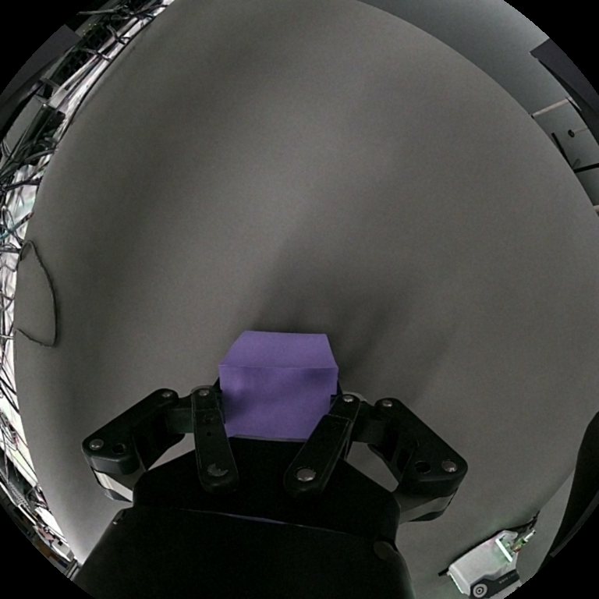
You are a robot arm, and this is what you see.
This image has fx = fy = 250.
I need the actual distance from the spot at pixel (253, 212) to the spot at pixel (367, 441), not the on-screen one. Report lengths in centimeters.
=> 16.4 cm
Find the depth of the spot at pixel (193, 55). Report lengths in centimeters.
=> 15.0 cm
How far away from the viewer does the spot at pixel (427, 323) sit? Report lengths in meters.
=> 0.185 m
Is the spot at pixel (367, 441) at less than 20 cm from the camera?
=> Yes
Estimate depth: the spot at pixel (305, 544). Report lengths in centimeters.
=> 2.5 cm
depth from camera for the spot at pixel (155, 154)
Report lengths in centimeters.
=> 16.7 cm
